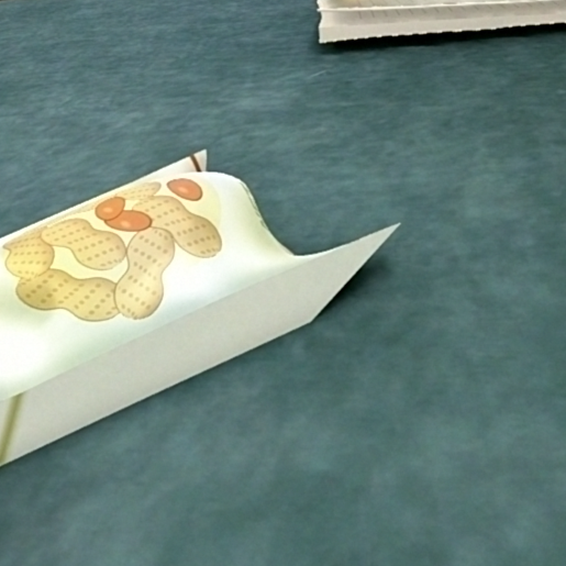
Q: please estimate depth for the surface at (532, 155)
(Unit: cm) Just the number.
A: 31.6
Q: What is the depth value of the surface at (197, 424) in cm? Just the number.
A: 19.6
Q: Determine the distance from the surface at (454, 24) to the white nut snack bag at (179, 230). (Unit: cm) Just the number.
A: 29.6
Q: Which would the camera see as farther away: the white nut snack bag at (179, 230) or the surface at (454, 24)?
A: surface at (454, 24)
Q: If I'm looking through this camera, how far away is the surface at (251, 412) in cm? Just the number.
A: 19.8
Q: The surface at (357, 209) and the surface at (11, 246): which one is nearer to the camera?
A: surface at (11, 246)
